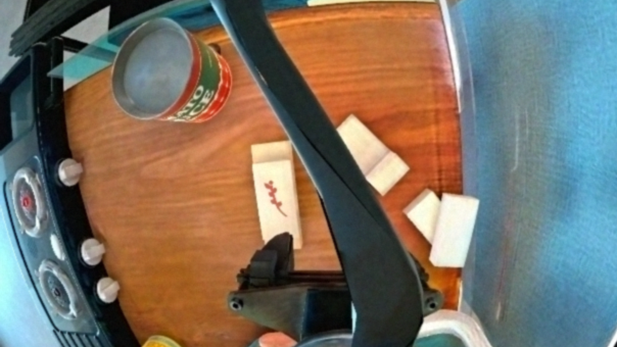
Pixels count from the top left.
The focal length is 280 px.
Q: Gripper-to-dark toy stove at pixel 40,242 alignment offset, please.
[A] 35.1 cm right; 2.1 cm up
[B] 35.1 cm left; 2.1 cm down
[C] 35.1 cm right; 2.1 cm down
[D] 35.1 cm left; 2.1 cm up
A: [B]
Q: Please say distance from gripper finger tip until the spot at pixel 303,36.
[A] 169.0 cm
[B] 79.4 cm
[C] 37.4 cm
[D] 17.6 cm
A: [D]
Q: whats the distance to the rectangular block at 442,254 from the gripper fingers
[A] 5.0 cm
[B] 9.9 cm
[C] 2.5 cm
A: [B]
Q: Looking at the image, is the spot at pixel 435,270 situated on the gripper's left or right?
[A] left
[B] right
A: [B]
Q: In gripper-forward terms, how far away is the dark toy stove from the tips?
[A] 0.9 cm
[B] 2.1 cm
A: [B]
Q: For the hand to aim right at the spot at pixel 281,343, up or down according to its camera?
[A] down
[B] up
A: [A]
